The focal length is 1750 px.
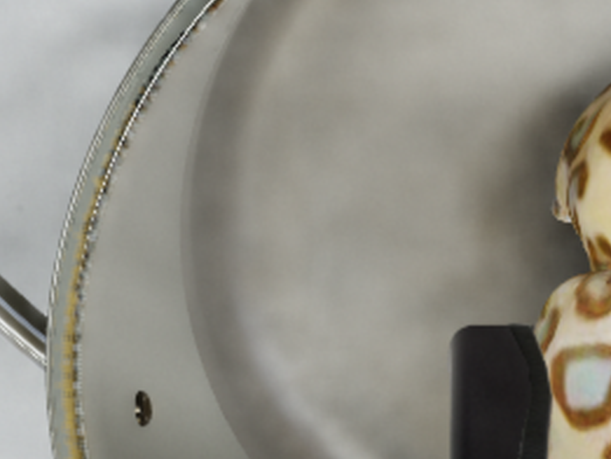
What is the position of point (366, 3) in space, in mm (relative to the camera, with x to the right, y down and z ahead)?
(8, -29, 225)

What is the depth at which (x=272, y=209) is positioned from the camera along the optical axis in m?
0.23

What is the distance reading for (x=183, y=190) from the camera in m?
0.22

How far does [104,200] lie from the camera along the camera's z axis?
0.17m

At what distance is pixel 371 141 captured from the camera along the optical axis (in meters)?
0.23

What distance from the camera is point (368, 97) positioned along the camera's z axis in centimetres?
23.0

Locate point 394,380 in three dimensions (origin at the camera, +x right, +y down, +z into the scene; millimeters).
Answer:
(12, 21, 243)

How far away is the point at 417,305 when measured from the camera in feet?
0.78

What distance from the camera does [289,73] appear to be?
229 millimetres

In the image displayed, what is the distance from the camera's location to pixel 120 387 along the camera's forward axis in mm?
196

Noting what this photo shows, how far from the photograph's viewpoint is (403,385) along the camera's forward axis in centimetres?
24.3
